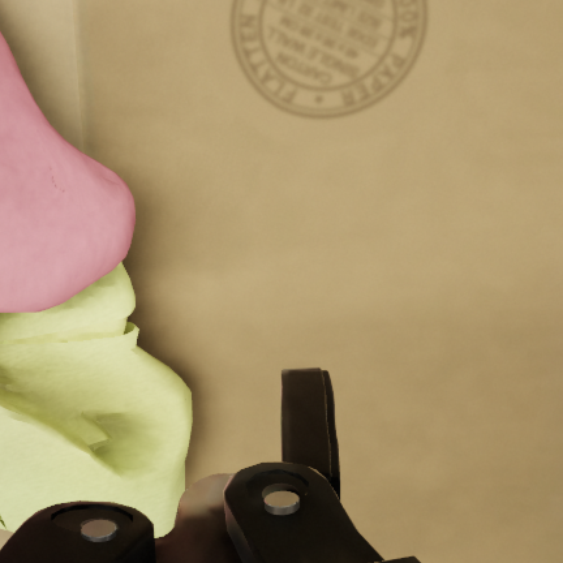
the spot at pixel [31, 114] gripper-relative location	Left: 0.098 m, then up: 0.023 m, then forward: 0.137 m.
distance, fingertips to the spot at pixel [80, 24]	0.192 m.
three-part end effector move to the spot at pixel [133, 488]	Left: 0.078 m, then down: 0.084 m, then forward: 0.141 m.
